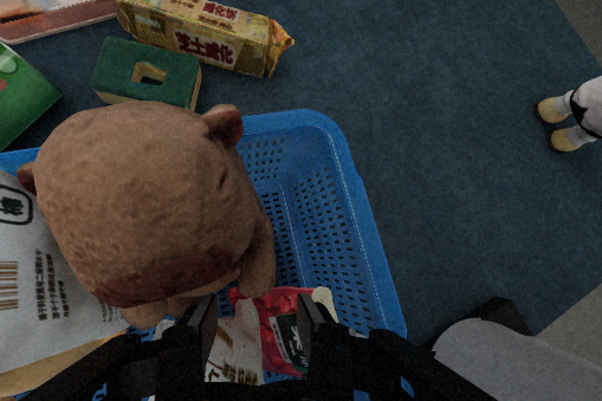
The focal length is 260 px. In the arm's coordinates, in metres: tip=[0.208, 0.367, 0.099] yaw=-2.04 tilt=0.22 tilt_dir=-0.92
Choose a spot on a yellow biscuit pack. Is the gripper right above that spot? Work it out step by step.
Yellow biscuit pack: pixel (142, 13)
Spot straight below the gripper: (246, 285)
Offset right in the image: about -0.114 m
Offset up in the image: about 0.287 m
Image right, in the arm's axes = (cos(yaw), sin(yaw)) = (cos(-2.04), sin(-2.04)) = (-0.452, -0.892)
Image up, in the arm's axes = (-sin(yaw), cos(yaw)) = (0.892, -0.452)
Move = offset right * image right + offset up * image up = -0.114 * (-0.452, -0.892) + 0.287 * (0.892, -0.452) = (0.308, -0.028) m
New position = tip + move = (0.208, 0.367) + (0.308, -0.028) = (0.516, 0.339) m
Length of the move = sqrt(0.308^2 + (-0.028)^2) = 0.309 m
Lined up (within 0.02 m)? 0.309 >= 0.02, so no
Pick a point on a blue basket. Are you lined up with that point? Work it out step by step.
Blue basket: pixel (298, 131)
Spot straight below the gripper: (246, 285)
Offset right in the image: about 0.043 m
Offset up in the image: about 0.137 m
Image right, in the arm's axes = (cos(yaw), sin(yaw)) = (cos(-2.04), sin(-2.04)) = (-0.452, -0.892)
Image up, in the arm's axes = (-sin(yaw), cos(yaw)) = (0.892, -0.452)
Move = offset right * image right + offset up * image up = 0.043 * (-0.452, -0.892) + 0.137 * (0.892, -0.452) = (0.103, -0.100) m
New position = tip + move = (0.208, 0.367) + (0.103, -0.100) = (0.311, 0.267) m
Length of the move = sqrt(0.103^2 + (-0.100)^2) = 0.144 m
Lined up (within 0.02 m)? 0.144 >= 0.02, so no
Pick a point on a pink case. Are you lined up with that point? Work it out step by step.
Pink case: pixel (38, 7)
Spot straight below the gripper: (246, 285)
Offset right in the image: about -0.238 m
Offset up in the image: about 0.310 m
Image right, in the arm's axes = (cos(yaw), sin(yaw)) = (cos(-2.04), sin(-2.04)) = (-0.452, -0.892)
Image up, in the arm's axes = (-sin(yaw), cos(yaw)) = (0.892, -0.452)
Move = offset right * image right + offset up * image up = -0.238 * (-0.452, -0.892) + 0.310 * (0.892, -0.452) = (0.384, 0.072) m
New position = tip + move = (0.208, 0.367) + (0.384, 0.072) = (0.592, 0.439) m
Length of the move = sqrt(0.384^2 + 0.072^2) = 0.391 m
Lined up (within 0.02 m)? 0.391 >= 0.02, so no
